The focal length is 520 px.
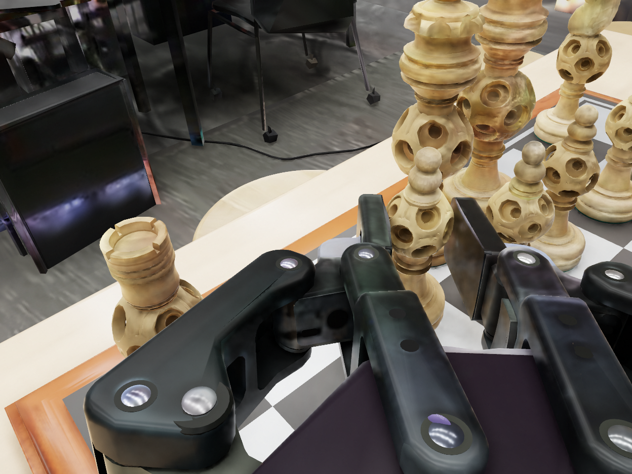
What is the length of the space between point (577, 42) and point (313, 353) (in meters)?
0.207

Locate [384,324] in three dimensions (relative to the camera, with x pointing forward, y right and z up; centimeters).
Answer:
(9.3, 1.2, -1.5)

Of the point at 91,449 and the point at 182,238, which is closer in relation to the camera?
the point at 91,449

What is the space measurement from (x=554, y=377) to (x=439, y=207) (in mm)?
75

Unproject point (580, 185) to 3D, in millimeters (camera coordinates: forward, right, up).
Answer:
(191, 97, 19)

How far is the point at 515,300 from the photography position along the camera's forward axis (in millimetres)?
112

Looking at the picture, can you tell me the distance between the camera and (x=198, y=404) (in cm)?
8.0

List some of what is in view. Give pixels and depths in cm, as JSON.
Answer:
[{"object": "pale pawn", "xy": [532, 215], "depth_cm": 16.9}]

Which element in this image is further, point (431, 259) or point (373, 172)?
point (373, 172)

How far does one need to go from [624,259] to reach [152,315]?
0.631 feet

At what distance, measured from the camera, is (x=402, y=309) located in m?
0.097

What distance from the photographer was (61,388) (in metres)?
0.188

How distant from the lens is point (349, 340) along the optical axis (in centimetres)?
12.8

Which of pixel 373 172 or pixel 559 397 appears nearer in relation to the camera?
pixel 559 397

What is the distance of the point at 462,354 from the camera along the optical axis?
0.097 metres

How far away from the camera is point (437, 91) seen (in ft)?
0.584

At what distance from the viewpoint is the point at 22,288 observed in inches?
66.70
